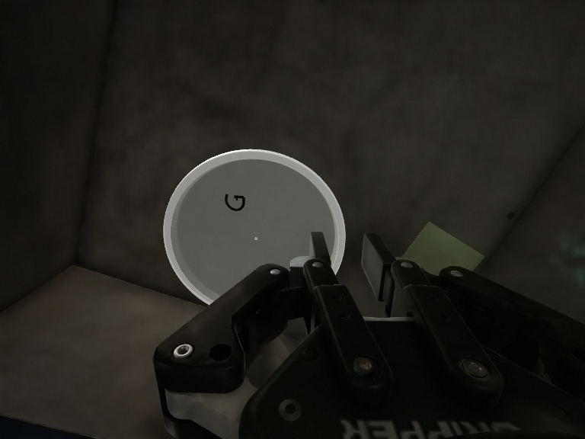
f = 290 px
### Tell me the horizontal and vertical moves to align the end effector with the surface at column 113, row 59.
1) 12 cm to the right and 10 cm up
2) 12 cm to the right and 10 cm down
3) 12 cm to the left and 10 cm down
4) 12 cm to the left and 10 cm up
4) 12 cm to the left and 10 cm up

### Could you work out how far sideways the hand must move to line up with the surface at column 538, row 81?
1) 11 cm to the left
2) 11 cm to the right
2) 11 cm to the right

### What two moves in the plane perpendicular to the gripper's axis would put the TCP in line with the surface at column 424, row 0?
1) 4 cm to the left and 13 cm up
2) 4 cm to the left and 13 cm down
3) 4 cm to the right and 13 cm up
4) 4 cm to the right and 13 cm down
3) 4 cm to the right and 13 cm up

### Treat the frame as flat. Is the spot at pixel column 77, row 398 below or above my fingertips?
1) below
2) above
1) below

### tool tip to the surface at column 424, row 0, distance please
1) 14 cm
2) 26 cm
1) 14 cm

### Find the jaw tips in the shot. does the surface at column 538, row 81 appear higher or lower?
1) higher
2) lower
1) higher

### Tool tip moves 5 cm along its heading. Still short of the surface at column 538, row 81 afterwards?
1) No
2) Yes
1) No

